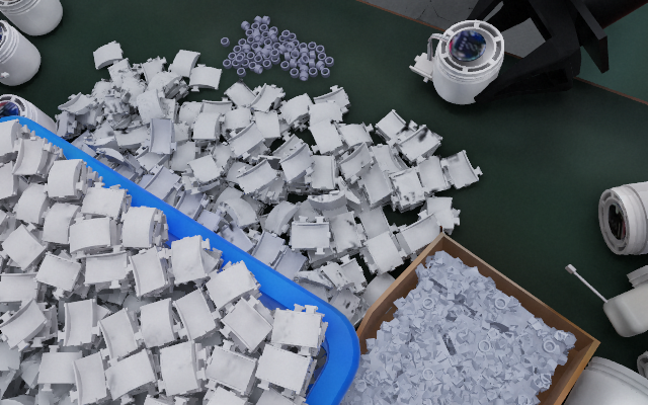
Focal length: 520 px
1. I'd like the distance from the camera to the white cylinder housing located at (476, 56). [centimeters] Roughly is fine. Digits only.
42
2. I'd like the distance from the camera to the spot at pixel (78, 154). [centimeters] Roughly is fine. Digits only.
43
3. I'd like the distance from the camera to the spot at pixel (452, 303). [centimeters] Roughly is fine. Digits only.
38
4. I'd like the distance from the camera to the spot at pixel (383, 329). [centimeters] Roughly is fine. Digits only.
37
